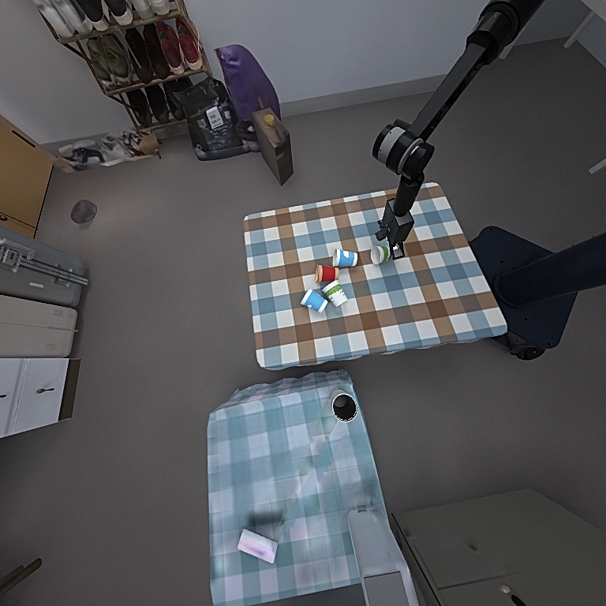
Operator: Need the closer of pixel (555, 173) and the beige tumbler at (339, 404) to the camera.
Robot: The beige tumbler at (339, 404).
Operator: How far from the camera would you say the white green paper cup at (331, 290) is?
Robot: 26.4 inches.
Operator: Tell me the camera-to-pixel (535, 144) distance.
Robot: 57.1 inches.
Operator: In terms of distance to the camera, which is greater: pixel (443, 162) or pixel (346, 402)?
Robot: Pixel (443, 162).
